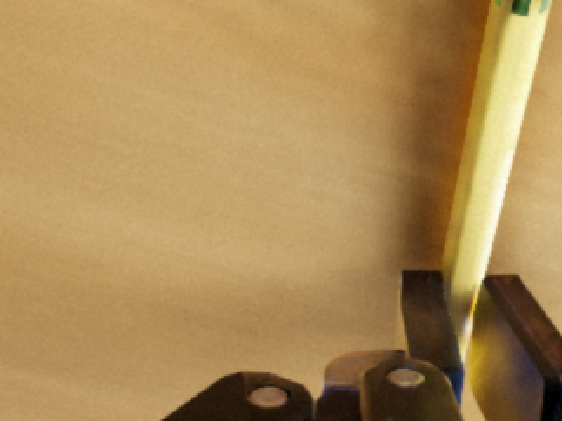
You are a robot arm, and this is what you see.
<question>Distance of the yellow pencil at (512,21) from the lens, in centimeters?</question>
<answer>12.2 cm</answer>
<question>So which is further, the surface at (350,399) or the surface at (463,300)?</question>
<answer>the surface at (463,300)</answer>
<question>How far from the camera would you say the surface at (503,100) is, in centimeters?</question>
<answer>13.1 cm</answer>
